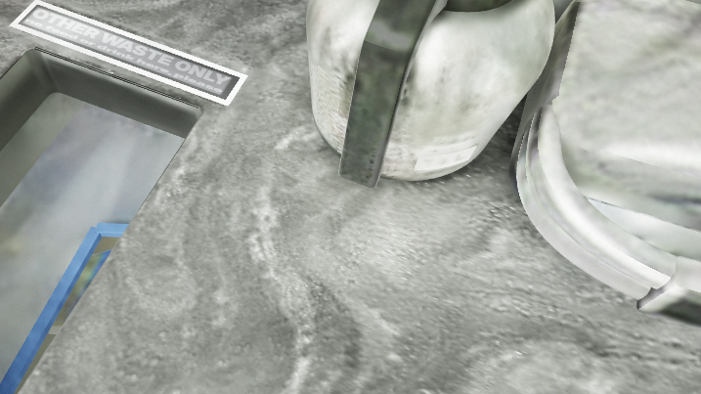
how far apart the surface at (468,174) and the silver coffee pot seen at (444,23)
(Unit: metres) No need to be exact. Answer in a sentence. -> They're about 0.14 m apart.
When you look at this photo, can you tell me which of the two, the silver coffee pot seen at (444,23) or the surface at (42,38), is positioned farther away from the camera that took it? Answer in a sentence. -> The more distant is the surface at (42,38).
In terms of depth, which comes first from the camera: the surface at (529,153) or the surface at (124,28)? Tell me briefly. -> The surface at (529,153), I think.
